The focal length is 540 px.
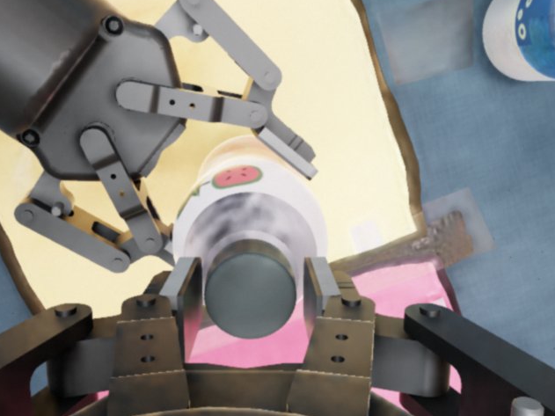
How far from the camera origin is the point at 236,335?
0.172 metres

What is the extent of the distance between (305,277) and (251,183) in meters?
0.049

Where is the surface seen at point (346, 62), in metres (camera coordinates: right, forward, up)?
(0.045, 0.358, 0.096)

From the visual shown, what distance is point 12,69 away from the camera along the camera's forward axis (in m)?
0.206

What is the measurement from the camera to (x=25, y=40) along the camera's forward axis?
0.204 metres

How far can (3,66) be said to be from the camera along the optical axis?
205 millimetres

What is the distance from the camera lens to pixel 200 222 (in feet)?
0.666

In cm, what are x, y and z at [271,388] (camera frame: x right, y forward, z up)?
(-0.1, 10.0, -3.3)

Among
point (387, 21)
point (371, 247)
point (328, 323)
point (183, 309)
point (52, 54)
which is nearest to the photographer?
point (328, 323)

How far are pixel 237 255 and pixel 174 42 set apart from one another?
22.8cm

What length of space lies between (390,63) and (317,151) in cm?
7.5

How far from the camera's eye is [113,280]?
0.389 metres

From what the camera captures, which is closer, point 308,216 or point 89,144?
point 308,216

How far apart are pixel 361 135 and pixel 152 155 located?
16.5 centimetres

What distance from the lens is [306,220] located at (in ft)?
0.682

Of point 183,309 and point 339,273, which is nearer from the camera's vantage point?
point 183,309

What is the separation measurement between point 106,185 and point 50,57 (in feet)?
0.208

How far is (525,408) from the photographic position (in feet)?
0.306

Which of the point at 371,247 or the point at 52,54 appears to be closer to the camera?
the point at 52,54

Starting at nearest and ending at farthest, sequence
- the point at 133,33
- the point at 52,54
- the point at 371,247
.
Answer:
1. the point at 52,54
2. the point at 133,33
3. the point at 371,247

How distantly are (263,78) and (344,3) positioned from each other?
0.435ft

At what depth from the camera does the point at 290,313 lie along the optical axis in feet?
0.564

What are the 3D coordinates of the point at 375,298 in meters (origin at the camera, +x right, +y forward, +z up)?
(0.071, 0.396, -0.066)
